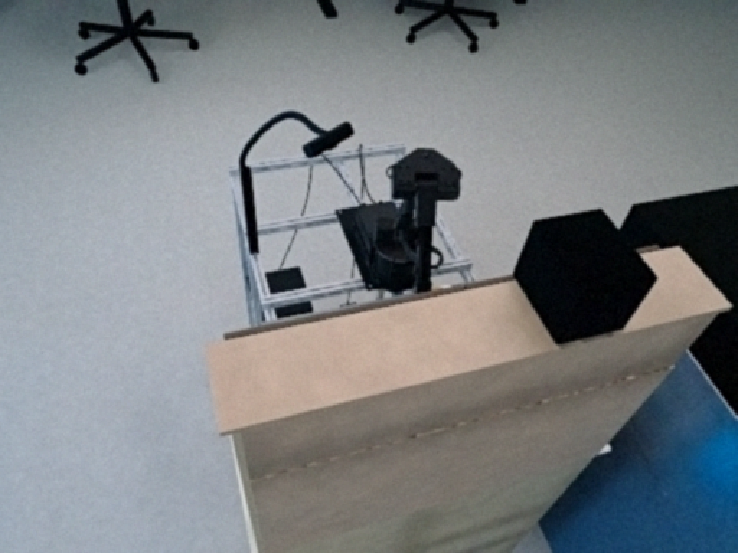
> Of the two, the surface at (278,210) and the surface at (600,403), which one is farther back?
surface at (278,210)
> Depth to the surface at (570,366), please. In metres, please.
0.721
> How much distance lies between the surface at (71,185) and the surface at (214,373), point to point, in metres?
2.133
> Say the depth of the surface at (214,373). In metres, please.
0.618
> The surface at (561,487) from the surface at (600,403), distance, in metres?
0.382
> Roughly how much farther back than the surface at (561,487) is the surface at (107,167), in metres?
1.338
